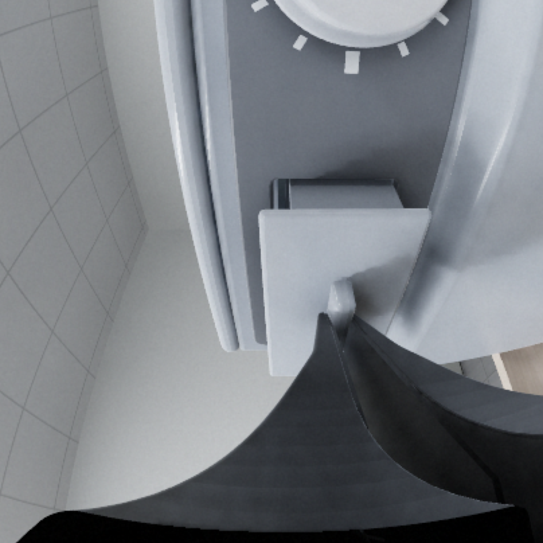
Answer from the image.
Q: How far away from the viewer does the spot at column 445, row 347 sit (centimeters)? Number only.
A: 16.3
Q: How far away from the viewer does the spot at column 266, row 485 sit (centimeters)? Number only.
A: 2.4
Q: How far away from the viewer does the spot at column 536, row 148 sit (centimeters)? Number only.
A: 7.6
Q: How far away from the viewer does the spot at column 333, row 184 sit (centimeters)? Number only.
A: 10.7
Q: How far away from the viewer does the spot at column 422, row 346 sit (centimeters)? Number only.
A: 15.9
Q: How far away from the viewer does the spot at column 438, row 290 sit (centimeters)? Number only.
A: 12.9
